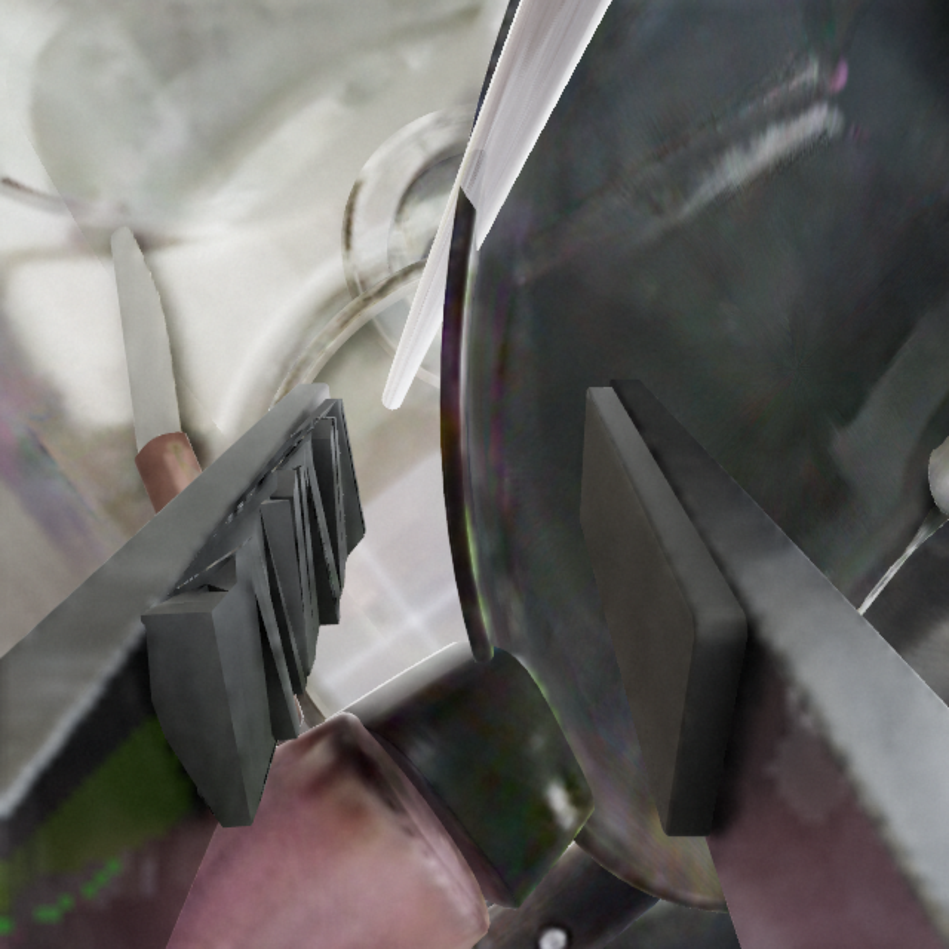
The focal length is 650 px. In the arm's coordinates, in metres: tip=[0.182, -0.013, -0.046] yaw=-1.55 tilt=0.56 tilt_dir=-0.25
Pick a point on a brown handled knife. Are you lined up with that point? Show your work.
Brown handled knife: pixel (151, 377)
Going straight down, the gripper lands at: (464, 463)
Error right in the picture ≈ -0.078 m
Error up in the picture ≈ 0.039 m
Picture right, in the arm's axes = (cos(yaw), sin(yaw)) = (cos(-1.55), sin(-1.55)) = (0.021, -1.000)
Picture up, in the arm's axes = (-sin(yaw), cos(yaw)) = (1.000, 0.021)
Move = error right × picture right + error up × picture up = -0.078 × (0.021, -1.000) + 0.039 × (1.000, 0.021) = (0.037, 0.079) m
Goal = tip + move = (0.182, -0.013) + (0.037, 0.079) = (0.219, 0.066) m
Distance to move = √(0.037² + 0.079²) = 0.087 m
Lined up (within 0.02 m)? 0.087 ≥ 0.02, so no
